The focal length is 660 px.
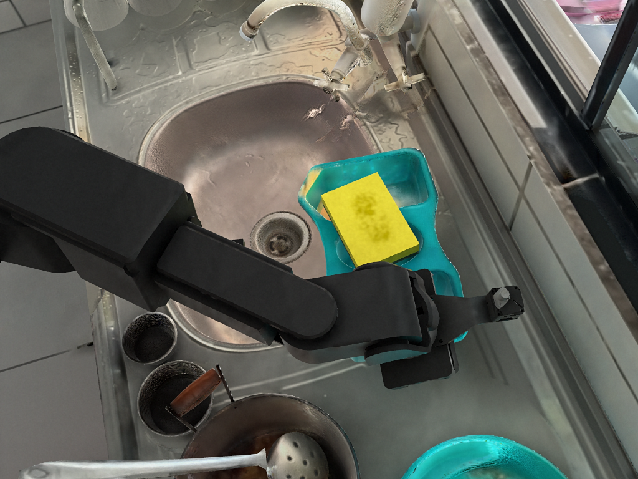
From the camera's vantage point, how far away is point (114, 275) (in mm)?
531

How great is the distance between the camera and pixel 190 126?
3.311 ft

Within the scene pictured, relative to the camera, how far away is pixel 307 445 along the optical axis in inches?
27.34

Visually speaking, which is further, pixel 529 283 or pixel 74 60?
pixel 74 60

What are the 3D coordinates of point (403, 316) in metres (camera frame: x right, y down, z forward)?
(0.066, 0.060, 0.513)

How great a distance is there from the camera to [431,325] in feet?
1.82

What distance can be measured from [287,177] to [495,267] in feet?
1.24

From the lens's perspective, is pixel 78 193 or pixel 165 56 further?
pixel 165 56

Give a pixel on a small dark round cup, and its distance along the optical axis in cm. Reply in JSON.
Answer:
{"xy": [146, 340], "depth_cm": 79.7}

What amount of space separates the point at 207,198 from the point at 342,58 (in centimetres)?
31.2

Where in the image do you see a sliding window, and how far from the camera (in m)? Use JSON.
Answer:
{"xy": [532, 58], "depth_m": 0.717}

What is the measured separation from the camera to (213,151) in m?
1.06

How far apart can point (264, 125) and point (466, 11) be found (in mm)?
392

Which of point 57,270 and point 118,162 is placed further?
point 57,270

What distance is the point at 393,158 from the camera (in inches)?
31.25

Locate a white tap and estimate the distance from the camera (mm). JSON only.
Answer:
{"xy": [359, 49], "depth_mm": 879}

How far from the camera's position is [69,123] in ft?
3.20

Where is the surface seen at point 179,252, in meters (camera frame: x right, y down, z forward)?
(-0.112, 0.011, 0.526)

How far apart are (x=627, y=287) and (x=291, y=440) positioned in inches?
14.33

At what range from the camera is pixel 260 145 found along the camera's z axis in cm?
106.9
